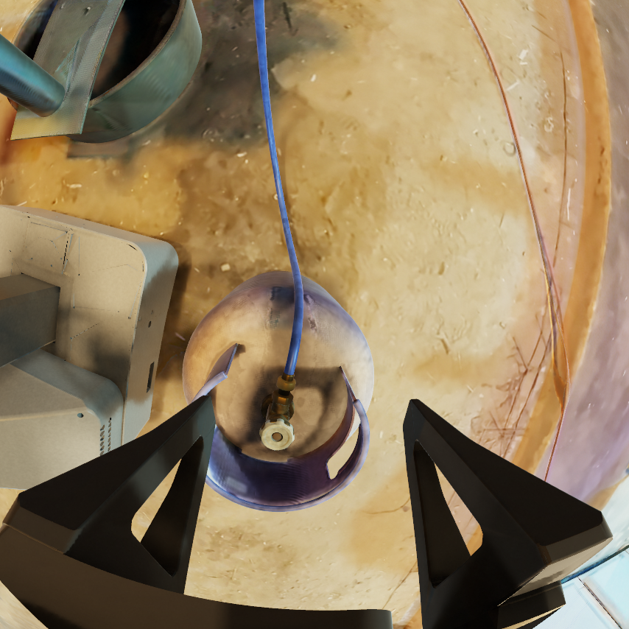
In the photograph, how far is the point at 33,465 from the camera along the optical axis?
0.408 meters

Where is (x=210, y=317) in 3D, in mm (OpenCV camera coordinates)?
(-147, 4, 455)

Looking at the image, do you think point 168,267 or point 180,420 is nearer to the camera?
point 180,420

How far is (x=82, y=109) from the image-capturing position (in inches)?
18.23

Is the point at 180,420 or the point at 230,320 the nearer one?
the point at 180,420

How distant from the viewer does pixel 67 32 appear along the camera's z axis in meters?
0.397

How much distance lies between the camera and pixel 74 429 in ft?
1.474

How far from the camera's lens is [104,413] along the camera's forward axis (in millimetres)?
499

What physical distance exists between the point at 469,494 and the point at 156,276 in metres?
0.639

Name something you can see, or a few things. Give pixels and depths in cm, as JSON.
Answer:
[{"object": "reddish-brown cord", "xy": [566, 401], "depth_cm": 84.7}]

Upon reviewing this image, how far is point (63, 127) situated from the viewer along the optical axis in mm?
464

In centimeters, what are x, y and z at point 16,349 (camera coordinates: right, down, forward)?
(-51.6, 6.4, 41.3)

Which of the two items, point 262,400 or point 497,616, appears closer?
point 497,616

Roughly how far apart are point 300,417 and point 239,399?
86 millimetres

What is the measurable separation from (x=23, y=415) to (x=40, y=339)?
0.532 feet

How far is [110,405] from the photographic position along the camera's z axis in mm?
523

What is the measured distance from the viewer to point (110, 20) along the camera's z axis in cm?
41.4

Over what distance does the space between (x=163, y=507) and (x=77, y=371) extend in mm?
619
